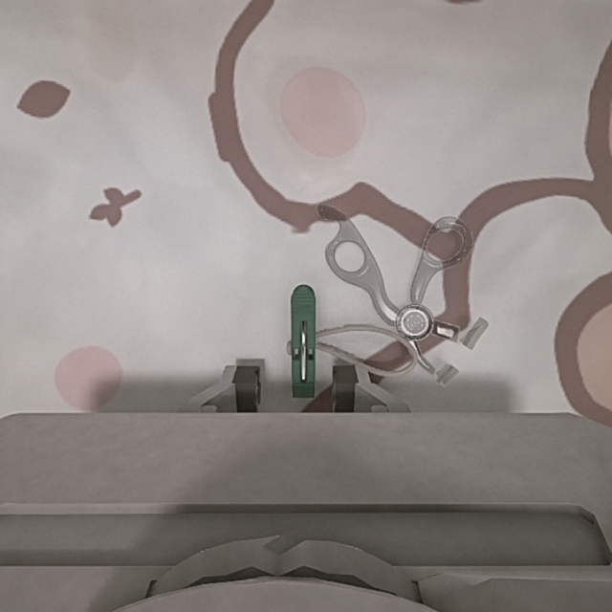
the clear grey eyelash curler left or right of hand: Right.
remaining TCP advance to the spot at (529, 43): 7.7 cm.
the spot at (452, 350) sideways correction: Right: 7.7 cm.
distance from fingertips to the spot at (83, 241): 12.6 cm.
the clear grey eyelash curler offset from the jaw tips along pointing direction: 0.9 cm.
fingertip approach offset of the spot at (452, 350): 1.9 cm.
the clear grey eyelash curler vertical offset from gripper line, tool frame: Up: 2.1 cm.
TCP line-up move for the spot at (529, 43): Right: 11.5 cm / up: 14.4 cm.
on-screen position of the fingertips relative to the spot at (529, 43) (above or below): Below.
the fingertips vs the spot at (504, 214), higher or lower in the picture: Lower.
